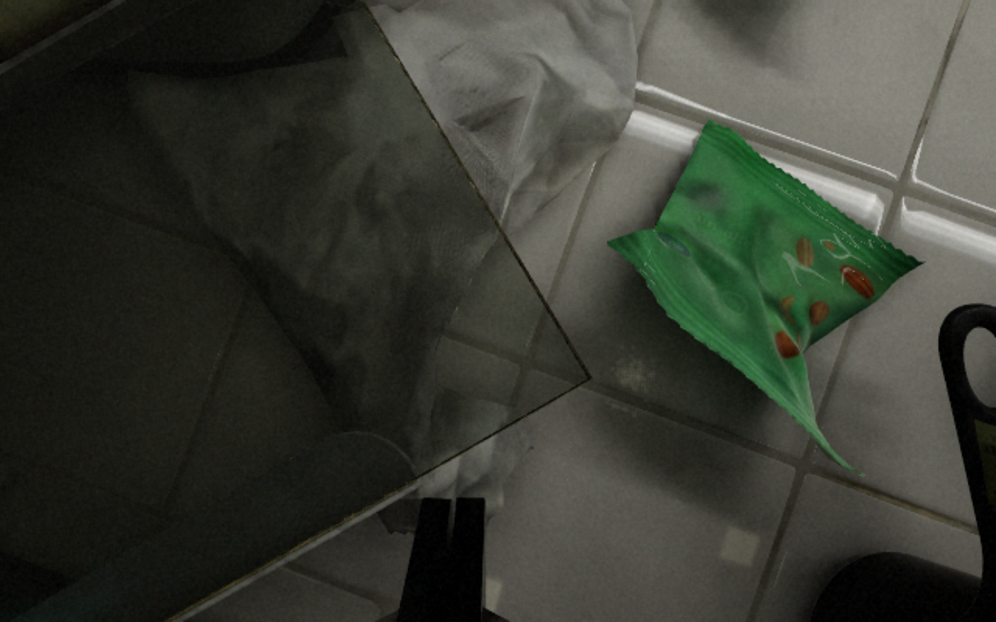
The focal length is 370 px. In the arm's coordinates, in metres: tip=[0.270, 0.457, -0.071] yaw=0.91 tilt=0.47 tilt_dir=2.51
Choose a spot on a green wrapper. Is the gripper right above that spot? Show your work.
Green wrapper: pixel (736, 293)
Going straight down, the gripper lands at: (462, 494)
Offset right in the picture ≈ 0.085 m
Offset up in the picture ≈ 0.061 m
Picture right, in the arm's axes = (cos(yaw), sin(yaw)) = (cos(0.91), sin(0.91)) = (0.614, 0.790)
Picture up, in the arm's axes = (-sin(yaw), cos(yaw)) = (-0.790, 0.614)
Move = offset right · picture right + offset up · picture up = 0.085 · (0.614, 0.790) + 0.061 · (-0.790, 0.614) = (0.004, 0.105) m
Target = tip + move = (0.270, 0.457) + (0.004, 0.105) = (0.274, 0.562) m
Length of the move = √(0.004² + 0.105²) = 0.105 m
Lined up (within 0.02 m)? 0.105 ≥ 0.02, so no
